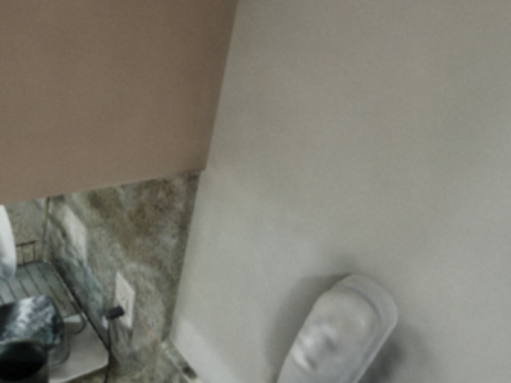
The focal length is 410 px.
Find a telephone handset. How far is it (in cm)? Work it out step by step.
Position in the image: (327, 354)
Opposite edges: (293, 343), (346, 376)
Size in the image = sqrt((346 - 293)**2 + (376 - 343)**2) = 62 px
Physical size ~ 5.8 cm
Depth = focal length * physical size / size in the image = 410 * 5.8 / 62 = 38.4 cm
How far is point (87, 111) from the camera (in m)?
0.401
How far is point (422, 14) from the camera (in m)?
0.307
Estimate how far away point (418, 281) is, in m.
0.361
